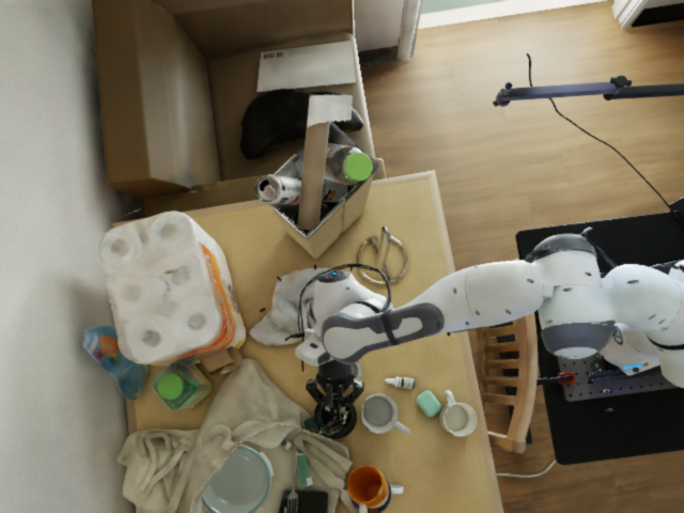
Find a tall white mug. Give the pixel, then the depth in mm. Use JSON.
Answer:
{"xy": [387, 418], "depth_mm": 1551}

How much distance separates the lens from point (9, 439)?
1.056 metres

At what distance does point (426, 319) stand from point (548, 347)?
20.9cm

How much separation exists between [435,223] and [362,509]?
2.407 feet

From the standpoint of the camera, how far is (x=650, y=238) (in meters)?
1.631

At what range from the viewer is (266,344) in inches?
62.65

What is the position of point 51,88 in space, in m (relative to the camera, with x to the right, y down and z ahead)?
(-0.682, -0.396, 1.460)

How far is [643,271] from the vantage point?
102.6cm

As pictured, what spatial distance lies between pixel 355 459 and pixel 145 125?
1.021m

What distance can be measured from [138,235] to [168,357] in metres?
0.275

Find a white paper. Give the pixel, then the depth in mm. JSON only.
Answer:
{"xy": [310, 60], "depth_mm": 2067}

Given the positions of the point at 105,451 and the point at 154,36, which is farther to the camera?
the point at 154,36

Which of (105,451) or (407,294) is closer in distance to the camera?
(105,451)

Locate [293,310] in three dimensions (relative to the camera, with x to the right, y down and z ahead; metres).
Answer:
(-0.123, 0.136, 1.567)

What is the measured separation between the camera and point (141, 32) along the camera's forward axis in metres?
1.723

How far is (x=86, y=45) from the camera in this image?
1739mm

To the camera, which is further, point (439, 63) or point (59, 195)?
point (439, 63)

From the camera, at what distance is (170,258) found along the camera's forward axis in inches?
53.08

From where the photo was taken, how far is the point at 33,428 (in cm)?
114.2
